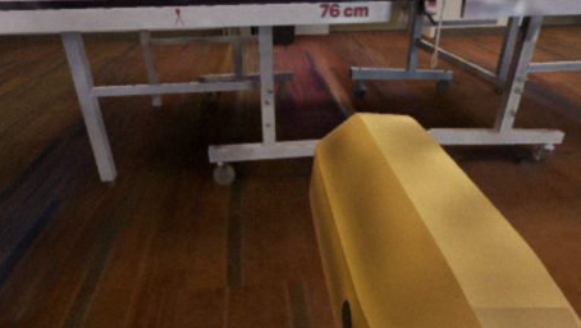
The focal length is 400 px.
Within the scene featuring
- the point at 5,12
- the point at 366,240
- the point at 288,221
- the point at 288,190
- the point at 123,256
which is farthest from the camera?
the point at 288,190

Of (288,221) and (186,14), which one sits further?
(288,221)

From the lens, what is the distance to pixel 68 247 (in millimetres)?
1336

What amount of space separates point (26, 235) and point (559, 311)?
167.4 centimetres

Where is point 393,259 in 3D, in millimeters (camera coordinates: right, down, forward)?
(16, 14, 60)

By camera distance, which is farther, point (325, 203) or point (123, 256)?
point (123, 256)

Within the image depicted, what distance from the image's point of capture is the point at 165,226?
4.706ft

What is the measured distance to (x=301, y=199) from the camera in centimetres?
157.6

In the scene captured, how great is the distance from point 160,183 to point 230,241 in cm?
51.8

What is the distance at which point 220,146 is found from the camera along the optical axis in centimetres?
160.7

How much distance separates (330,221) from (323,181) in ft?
0.041

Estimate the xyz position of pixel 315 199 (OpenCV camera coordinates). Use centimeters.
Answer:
(0.6, 0.9, 9.9)

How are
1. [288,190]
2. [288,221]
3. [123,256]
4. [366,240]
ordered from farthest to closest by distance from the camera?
[288,190], [288,221], [123,256], [366,240]

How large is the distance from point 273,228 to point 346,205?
4.449 feet

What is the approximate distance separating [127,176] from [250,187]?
0.561 metres

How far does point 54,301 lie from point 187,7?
911mm

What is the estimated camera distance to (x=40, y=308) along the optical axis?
1.112m

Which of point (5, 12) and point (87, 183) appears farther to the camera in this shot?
point (87, 183)

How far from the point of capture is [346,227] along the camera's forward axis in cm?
7.3

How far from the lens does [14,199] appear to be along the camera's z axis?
1602 mm

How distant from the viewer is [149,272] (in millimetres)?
1231

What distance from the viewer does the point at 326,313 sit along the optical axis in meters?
1.084

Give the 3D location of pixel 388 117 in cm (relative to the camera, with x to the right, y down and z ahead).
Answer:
(2.5, -1.2, 10.1)
